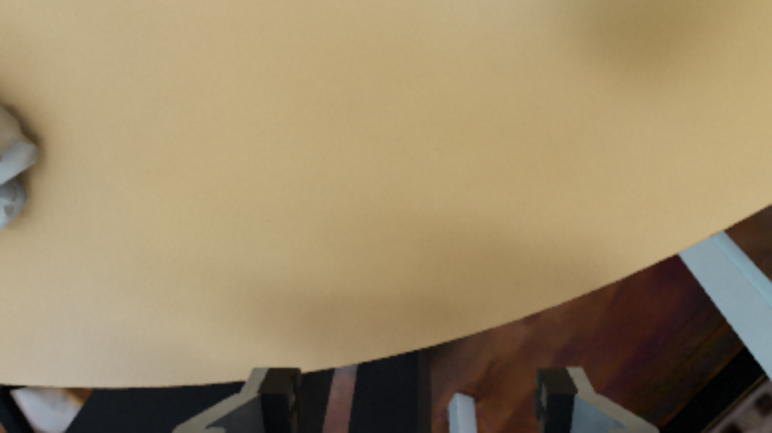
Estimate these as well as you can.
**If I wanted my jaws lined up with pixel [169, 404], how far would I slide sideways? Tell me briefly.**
18.9 centimeters left or so.

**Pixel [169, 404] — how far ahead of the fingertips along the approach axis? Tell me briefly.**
18.0 centimeters or so.

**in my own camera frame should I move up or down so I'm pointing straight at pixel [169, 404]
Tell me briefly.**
Looks like down.

